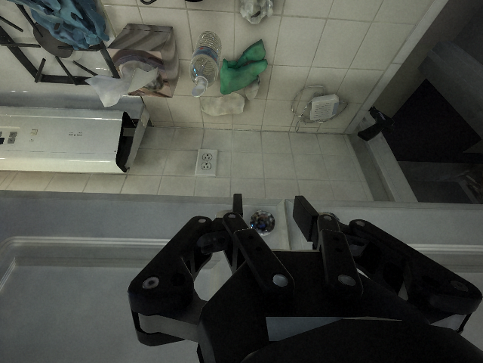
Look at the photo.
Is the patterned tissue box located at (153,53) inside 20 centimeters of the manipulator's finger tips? No.
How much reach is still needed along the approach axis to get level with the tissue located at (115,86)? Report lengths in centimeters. 28.4 centimeters.
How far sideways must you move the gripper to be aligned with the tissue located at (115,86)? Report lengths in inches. Left 10.6 inches.
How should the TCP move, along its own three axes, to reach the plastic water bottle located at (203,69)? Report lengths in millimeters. Left 92 millimeters, up 160 millimeters and forward 299 millimeters.
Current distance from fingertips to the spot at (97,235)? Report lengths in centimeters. 19.3 centimeters.
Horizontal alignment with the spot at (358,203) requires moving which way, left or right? Right.
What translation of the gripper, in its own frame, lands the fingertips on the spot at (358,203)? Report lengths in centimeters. Right 14.0 centimeters, down 3.9 centimeters and forward 7.8 centimeters.
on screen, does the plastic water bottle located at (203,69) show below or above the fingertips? Above.
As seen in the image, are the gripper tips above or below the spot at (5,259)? Above.
